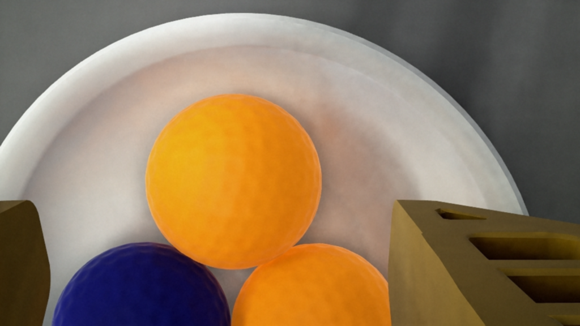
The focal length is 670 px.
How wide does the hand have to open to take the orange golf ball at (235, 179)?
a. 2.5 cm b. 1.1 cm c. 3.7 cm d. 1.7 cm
c
